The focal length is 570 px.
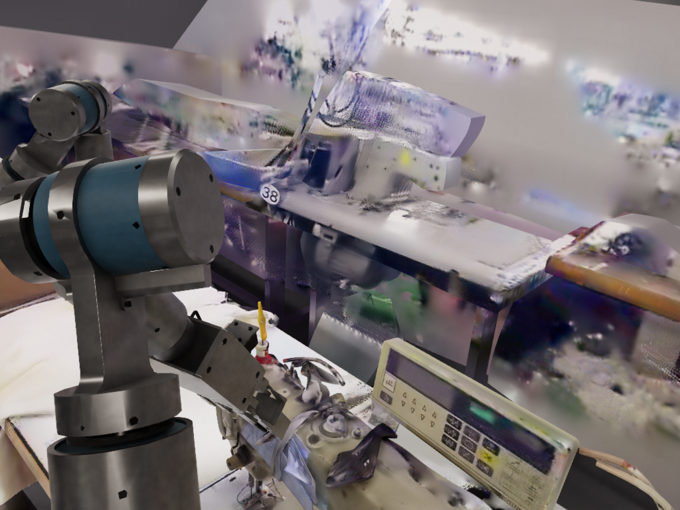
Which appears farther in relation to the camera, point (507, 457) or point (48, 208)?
point (507, 457)

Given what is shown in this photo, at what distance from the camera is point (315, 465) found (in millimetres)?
631

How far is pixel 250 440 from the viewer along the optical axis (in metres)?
0.703

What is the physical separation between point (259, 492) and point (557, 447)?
0.489 metres

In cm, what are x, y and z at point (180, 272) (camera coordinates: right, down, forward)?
(-8.1, 0.9, 28.8)

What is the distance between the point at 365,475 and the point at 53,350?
30.44 inches

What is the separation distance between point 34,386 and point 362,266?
1163mm

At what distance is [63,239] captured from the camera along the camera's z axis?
273 millimetres

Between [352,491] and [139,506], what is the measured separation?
0.371 metres

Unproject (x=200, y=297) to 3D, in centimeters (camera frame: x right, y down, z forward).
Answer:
(-32.4, 10.0, 132.1)

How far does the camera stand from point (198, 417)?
1003 millimetres

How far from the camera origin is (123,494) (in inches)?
10.35

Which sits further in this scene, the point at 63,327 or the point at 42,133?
the point at 63,327

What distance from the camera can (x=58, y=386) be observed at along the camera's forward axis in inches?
40.40

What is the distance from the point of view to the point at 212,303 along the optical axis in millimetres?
1300

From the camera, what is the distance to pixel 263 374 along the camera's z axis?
18.85 inches

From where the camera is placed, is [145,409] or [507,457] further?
[507,457]

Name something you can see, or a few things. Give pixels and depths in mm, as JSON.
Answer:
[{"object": "cloth strip", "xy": [277, 462], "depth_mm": 662}, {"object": "sewing machine", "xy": [532, 477], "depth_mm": 548}]
